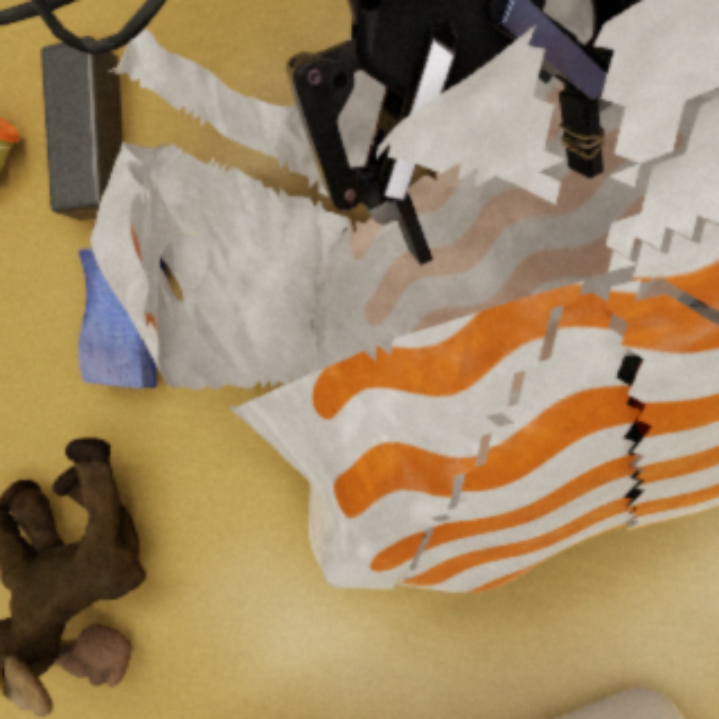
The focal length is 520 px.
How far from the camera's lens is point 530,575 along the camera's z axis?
35.1 cm

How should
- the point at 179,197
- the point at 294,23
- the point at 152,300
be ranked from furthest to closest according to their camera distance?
the point at 294,23 → the point at 179,197 → the point at 152,300

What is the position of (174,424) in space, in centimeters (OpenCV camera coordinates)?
(-15.6, 6.0, 43.0)

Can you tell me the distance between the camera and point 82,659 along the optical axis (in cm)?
41.7

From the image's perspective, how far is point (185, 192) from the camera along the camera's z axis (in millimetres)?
372

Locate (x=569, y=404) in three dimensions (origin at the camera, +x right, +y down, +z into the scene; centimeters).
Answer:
(6.9, 1.7, 17.5)

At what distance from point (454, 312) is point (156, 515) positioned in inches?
11.77

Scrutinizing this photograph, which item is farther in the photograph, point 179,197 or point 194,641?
point 194,641

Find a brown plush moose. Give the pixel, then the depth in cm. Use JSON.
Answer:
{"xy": [70, 573], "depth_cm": 38.3}

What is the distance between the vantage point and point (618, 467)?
0.664 feet

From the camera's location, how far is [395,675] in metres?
0.376

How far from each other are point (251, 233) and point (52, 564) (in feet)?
0.972

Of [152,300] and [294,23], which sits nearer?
[152,300]

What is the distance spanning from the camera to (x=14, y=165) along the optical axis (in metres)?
0.476

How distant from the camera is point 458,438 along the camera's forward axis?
191mm

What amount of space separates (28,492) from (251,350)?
0.264 metres

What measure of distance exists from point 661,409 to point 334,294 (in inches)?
9.94

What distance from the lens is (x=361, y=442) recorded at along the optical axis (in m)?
0.219
